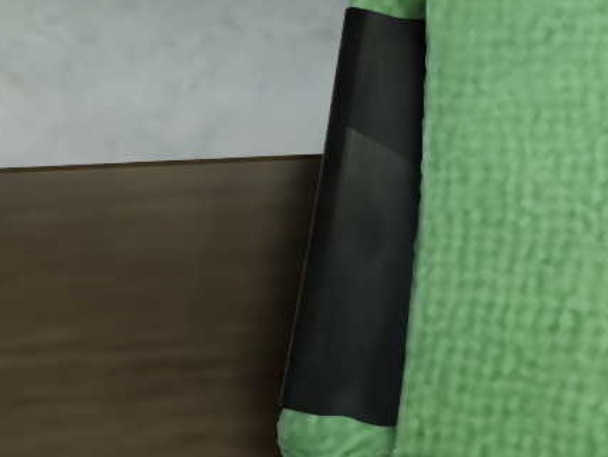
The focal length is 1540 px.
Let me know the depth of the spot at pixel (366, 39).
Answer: approximately 17.8 cm
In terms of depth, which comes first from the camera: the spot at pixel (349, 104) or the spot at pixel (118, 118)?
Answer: the spot at pixel (349, 104)
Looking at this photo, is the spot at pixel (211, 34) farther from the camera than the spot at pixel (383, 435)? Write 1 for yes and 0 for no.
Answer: 1
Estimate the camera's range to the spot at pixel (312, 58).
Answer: approximately 90.6 cm
